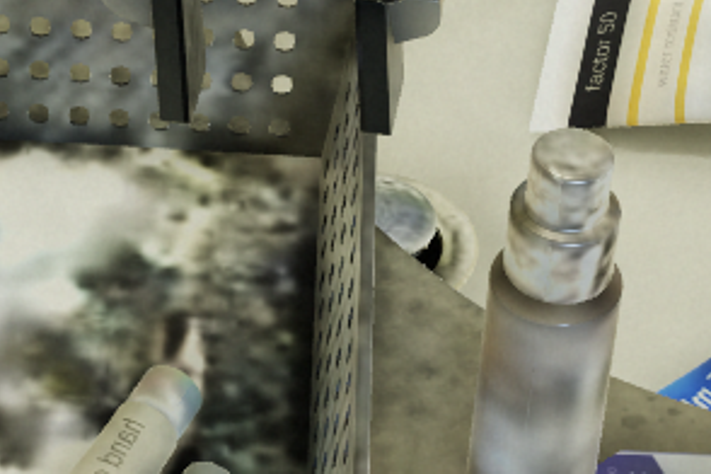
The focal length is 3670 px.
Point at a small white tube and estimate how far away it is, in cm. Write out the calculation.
Location: (148, 422)
Endpoints: (114, 413), (170, 456)
Span in the image = √((170 - 114)² + (456 - 413)²) = 71 px
Physical span ≈ 1.6 cm
Distance from the camera = focal length × physical span / span in the image = 3670 × 1.6 / 71 = 82.7 cm
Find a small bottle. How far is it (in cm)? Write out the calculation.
Location: (513, 426)
Endpoints: (479, 359), (608, 375)
Span in the image = √((608 - 479)² + (375 - 359)²) = 130 px
Physical span ≈ 2.7 cm
Distance from the camera = focal length × physical span / span in the image = 3670 × 2.7 / 130 = 76.2 cm
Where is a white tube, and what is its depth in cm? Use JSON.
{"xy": [646, 64], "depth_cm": 116.8}
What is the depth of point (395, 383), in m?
0.868
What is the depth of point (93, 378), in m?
0.857
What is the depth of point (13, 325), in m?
0.868
